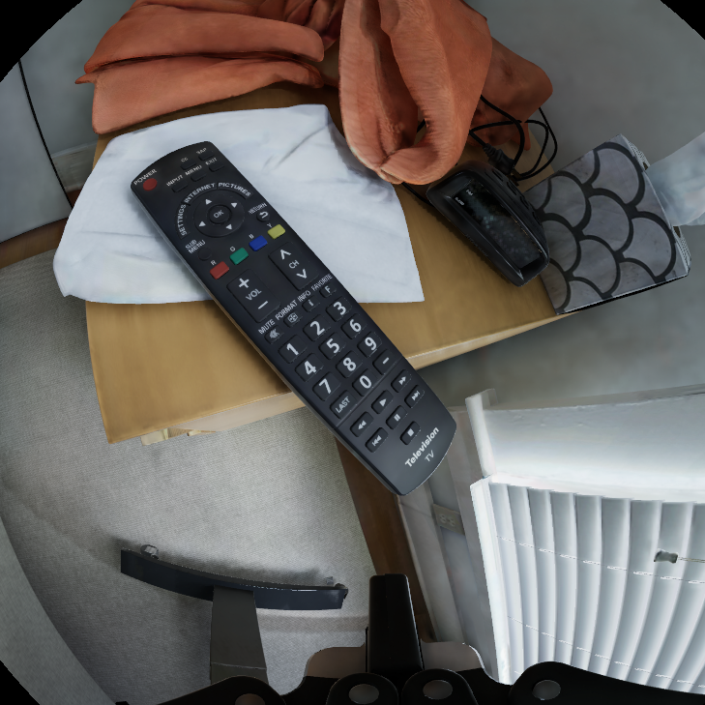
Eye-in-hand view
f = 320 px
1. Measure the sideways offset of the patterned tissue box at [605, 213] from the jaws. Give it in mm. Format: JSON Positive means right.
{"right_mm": 171}
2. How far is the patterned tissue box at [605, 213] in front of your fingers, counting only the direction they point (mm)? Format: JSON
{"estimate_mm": 97}
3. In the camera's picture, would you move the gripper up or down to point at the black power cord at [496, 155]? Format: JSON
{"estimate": "up"}
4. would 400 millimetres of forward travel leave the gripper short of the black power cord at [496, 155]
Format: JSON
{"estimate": false}
